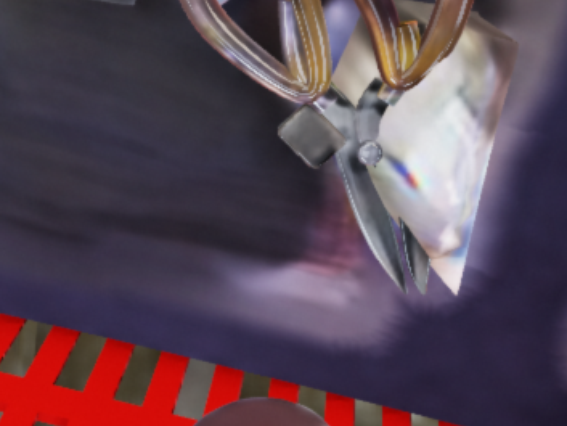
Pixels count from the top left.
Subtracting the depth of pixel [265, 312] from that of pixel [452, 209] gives -3 in.
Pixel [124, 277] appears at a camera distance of 17 in.
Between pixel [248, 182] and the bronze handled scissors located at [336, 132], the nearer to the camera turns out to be the bronze handled scissors located at [336, 132].
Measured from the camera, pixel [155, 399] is 17 in away.
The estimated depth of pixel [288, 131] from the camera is 14 in.
